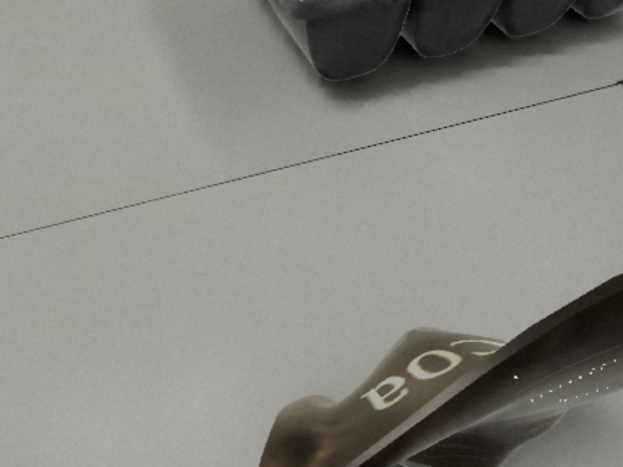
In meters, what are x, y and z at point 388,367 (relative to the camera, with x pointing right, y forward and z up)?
(0.030, 0.132, -0.053)

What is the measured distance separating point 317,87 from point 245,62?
0.096 m

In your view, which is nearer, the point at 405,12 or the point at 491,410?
the point at 491,410

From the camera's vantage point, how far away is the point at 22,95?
1.456 ft

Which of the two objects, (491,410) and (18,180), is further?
(18,180)

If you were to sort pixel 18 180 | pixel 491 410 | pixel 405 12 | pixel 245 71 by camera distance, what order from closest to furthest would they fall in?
pixel 491 410 → pixel 18 180 → pixel 405 12 → pixel 245 71

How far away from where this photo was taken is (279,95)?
17.42 inches

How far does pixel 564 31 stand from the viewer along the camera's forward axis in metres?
0.523

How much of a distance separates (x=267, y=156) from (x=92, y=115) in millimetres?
194

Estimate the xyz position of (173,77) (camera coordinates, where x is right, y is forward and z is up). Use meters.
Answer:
(-0.153, 0.464, 0.165)

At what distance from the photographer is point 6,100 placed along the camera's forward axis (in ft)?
1.435

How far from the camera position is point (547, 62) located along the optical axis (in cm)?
48.0

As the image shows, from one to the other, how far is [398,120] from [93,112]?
32.0 cm

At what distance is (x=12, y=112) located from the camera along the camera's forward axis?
0.425 meters

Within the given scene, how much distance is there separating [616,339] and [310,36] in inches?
15.65

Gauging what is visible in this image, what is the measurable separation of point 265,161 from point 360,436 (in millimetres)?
317

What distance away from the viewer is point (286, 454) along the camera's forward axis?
87 millimetres

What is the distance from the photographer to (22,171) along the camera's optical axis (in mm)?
370

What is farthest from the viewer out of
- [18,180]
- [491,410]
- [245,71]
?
[245,71]

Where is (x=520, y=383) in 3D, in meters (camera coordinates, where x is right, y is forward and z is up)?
(0.040, 0.064, -0.029)

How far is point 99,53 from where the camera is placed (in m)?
0.494

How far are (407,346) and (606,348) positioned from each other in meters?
0.084
